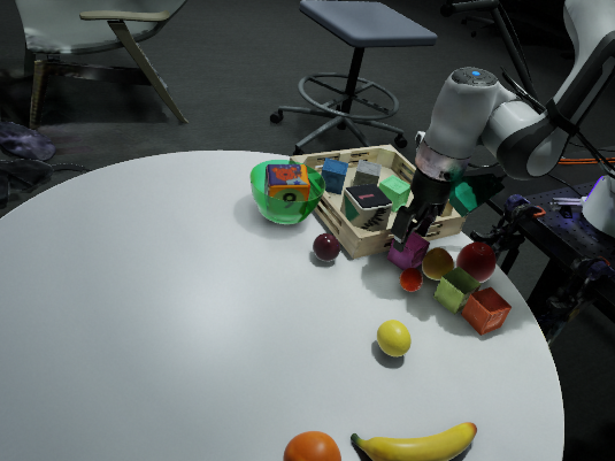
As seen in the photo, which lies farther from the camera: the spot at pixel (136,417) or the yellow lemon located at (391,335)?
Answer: the yellow lemon located at (391,335)
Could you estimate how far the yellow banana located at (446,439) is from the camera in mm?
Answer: 749 mm
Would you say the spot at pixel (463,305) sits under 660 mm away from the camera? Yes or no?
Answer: no
